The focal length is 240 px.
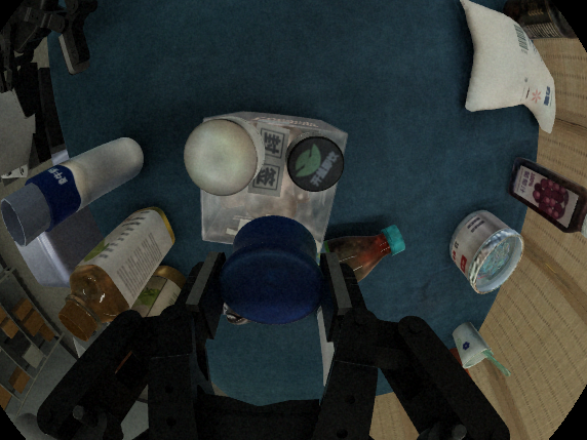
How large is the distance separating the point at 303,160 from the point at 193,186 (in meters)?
0.18

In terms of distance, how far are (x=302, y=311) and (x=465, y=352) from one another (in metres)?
0.49

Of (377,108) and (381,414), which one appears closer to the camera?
(377,108)

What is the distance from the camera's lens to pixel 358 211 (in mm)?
270

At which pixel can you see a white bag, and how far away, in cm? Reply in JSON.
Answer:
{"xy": [495, 72], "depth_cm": 15.4}

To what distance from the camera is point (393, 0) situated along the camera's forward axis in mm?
155

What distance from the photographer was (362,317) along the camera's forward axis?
0.230 feet

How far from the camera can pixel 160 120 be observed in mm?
215

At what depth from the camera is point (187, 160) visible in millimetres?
110

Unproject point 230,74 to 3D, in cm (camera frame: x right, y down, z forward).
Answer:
(-6.2, -14.5, 19.8)

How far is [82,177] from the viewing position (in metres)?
0.14

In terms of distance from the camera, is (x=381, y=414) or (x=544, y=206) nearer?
(x=544, y=206)

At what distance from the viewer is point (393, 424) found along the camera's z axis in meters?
0.83

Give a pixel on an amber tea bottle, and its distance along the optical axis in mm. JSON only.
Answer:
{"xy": [119, 280], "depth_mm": 166}

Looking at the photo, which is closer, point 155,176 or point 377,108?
point 377,108

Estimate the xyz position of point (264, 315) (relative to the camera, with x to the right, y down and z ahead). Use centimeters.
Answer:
(-1.4, 4.6, 10.7)

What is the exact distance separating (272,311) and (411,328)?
64 mm

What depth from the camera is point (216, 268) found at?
9.6 centimetres

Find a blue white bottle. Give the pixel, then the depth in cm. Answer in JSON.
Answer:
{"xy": [117, 164], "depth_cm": 18.2}

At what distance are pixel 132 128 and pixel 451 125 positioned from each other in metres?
0.37
